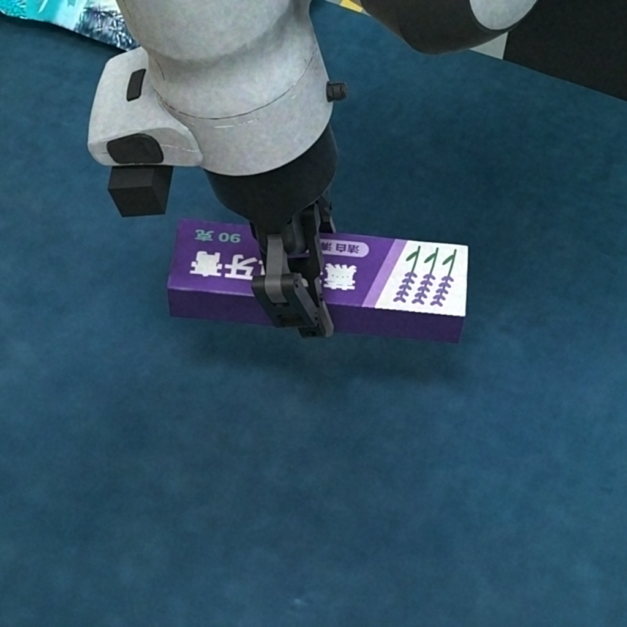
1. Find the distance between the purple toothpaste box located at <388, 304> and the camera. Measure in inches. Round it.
35 inches
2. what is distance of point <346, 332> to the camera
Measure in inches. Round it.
36 inches
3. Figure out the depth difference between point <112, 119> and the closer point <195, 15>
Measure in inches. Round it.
4 inches
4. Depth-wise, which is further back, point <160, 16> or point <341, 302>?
Point <341, 302>
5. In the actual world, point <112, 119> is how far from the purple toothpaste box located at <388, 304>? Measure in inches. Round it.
8 inches
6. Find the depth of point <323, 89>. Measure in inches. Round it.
30 inches
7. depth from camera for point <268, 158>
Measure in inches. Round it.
30 inches
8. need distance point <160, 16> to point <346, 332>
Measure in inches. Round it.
12 inches
